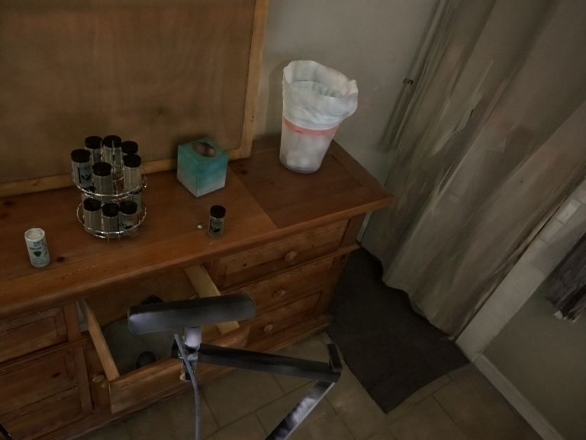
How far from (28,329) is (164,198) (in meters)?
0.505

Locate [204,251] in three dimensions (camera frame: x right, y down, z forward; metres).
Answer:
(-0.248, 0.089, 1.283)

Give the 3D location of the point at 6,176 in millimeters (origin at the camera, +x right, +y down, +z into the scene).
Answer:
(-783, -118, 1246)

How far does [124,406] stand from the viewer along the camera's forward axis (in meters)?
1.177

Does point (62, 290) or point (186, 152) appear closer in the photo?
point (62, 290)

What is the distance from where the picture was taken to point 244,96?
1508 millimetres

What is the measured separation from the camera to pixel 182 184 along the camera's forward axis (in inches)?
58.00

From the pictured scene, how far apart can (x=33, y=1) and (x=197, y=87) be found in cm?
47.1

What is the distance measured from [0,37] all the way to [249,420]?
154.0 cm

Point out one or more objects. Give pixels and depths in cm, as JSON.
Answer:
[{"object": "teal tissue box", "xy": [200, 160], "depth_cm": 137.6}, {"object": "wooden furniture", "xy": [51, 412], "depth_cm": 146.0}, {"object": "white bin", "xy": [324, 107], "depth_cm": 144.6}]

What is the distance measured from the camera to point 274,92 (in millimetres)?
1722

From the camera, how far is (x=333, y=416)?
192.4 cm

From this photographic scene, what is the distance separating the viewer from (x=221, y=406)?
1.855 m

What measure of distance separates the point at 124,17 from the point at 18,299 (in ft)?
2.430

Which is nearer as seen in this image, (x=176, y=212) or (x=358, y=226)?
(x=176, y=212)

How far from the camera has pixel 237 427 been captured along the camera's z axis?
1.807 m

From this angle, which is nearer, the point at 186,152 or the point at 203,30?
the point at 203,30

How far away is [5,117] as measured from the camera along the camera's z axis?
116.0cm
